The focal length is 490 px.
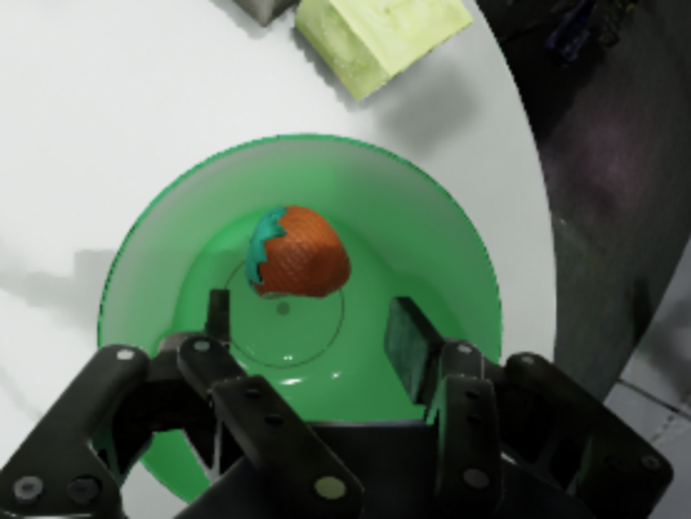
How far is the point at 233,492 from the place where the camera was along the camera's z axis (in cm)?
7.5

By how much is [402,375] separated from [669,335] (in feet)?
4.461

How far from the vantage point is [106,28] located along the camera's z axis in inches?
8.34

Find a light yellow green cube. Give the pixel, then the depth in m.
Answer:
[382,26], 0.194 m

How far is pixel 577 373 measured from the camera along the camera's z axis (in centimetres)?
121.2

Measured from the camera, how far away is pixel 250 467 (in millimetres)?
82

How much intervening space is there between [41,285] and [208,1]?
0.563 feet

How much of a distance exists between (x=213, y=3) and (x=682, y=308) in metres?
1.417

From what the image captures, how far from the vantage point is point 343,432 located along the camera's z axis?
0.315ft

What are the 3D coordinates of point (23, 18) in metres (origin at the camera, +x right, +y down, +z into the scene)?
(-0.159, -0.133, 0.199)

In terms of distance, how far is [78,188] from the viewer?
218 mm

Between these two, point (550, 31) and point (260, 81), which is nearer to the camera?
point (260, 81)

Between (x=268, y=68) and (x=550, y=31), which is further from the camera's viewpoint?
(x=550, y=31)

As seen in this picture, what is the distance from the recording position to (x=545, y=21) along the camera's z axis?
0.403 m

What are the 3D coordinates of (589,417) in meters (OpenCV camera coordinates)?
(0.061, 0.036, 0.107)

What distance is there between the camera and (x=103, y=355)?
0.103m

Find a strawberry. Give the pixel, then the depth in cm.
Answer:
(295, 263), 20.2 cm

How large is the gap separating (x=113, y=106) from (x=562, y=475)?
24.0cm

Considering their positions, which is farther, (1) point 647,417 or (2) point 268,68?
(1) point 647,417
